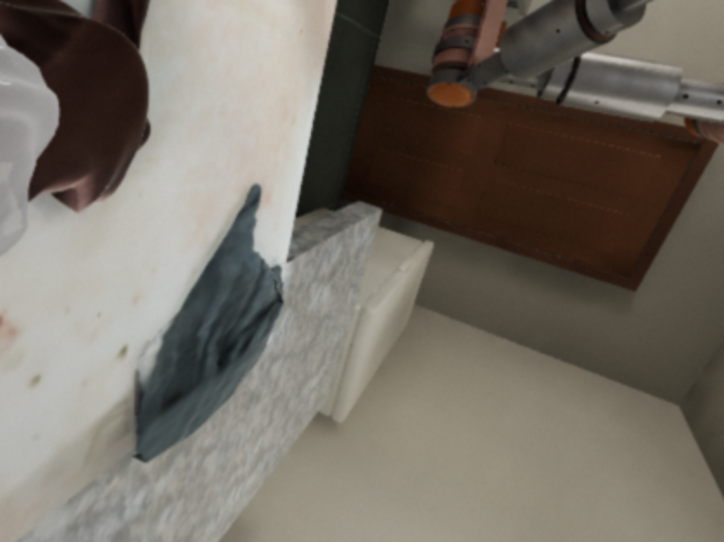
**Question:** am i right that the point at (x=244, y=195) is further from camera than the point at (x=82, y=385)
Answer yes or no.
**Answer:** yes

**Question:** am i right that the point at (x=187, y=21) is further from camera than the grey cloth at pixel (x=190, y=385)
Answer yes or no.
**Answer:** no

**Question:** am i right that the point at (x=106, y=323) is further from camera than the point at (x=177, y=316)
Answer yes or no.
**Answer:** no

